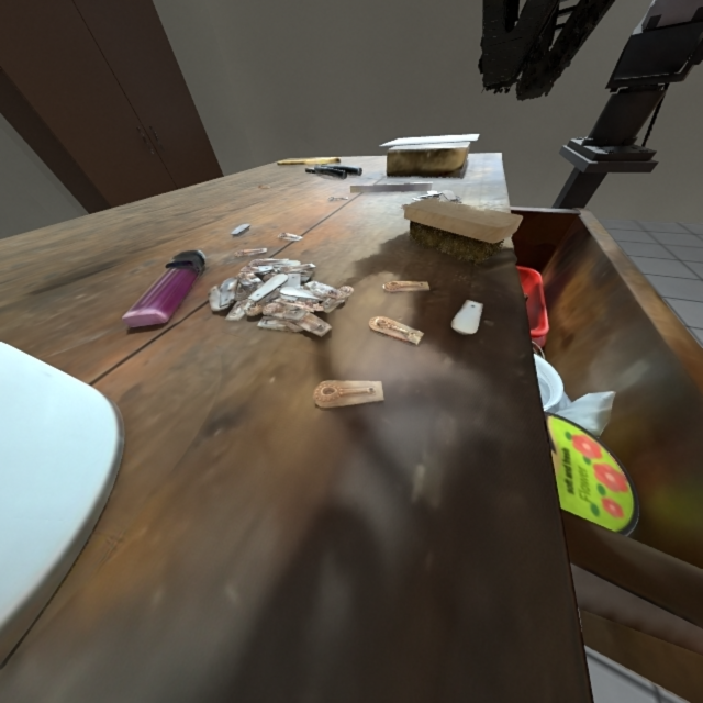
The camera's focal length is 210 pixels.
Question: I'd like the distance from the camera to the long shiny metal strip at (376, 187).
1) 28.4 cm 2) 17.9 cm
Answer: 1

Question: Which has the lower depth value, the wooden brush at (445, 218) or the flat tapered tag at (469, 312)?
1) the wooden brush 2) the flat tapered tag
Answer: 2

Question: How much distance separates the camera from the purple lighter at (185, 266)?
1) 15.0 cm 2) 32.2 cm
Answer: 1

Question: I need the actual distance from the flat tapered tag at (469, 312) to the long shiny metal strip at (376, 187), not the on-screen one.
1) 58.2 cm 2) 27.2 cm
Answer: 2

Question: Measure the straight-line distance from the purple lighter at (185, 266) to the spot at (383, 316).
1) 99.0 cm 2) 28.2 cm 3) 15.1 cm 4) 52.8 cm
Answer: 3

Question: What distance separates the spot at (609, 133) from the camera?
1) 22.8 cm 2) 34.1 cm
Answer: 2

